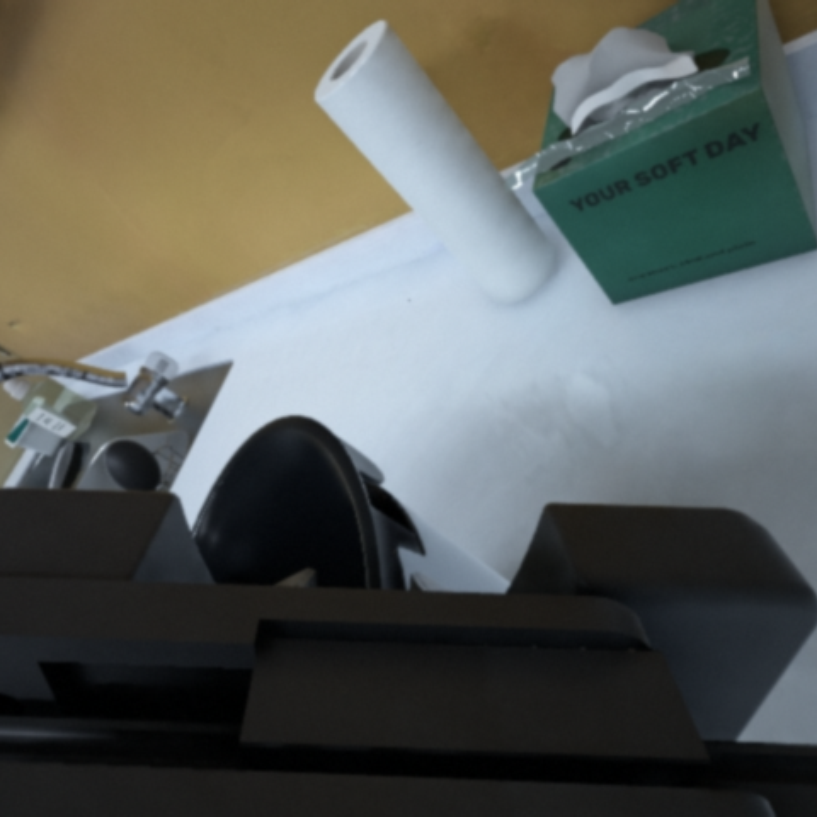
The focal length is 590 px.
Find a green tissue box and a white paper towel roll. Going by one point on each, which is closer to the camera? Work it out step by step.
Green tissue box: at (702, 194), depth ≈ 31.9 cm
White paper towel roll: at (395, 130), depth ≈ 37.8 cm
Compare the depths: 31.9 < 37.8
Answer: green tissue box
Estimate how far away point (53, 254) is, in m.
0.95
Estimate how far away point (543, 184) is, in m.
0.34
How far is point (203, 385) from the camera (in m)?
0.90
